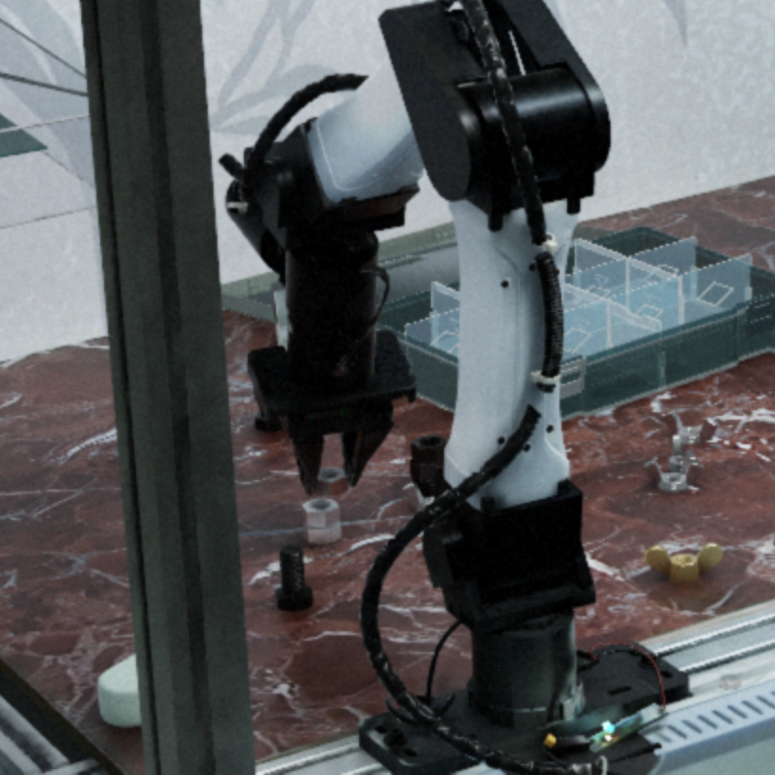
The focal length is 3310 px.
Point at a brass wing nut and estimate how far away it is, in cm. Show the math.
Pixel: (690, 573)
Opposite edges: (650, 566), (718, 562)
Size in the image = sqrt((718 - 650)^2 + (566 - 562)^2) = 68 px
Physical size: about 4.5 cm
Depth = focal length * physical size / size in the image = 3310 * 4.5 / 68 = 219.0 cm
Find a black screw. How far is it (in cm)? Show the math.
Pixel: (290, 569)
Opposite edges: (285, 546), (296, 612)
Size in the image = sqrt((296 - 285)^2 + (612 - 546)^2) = 67 px
Physical size: about 4.4 cm
Depth = focal length * physical size / size in the image = 3310 * 4.4 / 67 = 217.4 cm
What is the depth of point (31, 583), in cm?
223.0
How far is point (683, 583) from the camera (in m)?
2.180
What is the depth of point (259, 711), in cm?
204.1
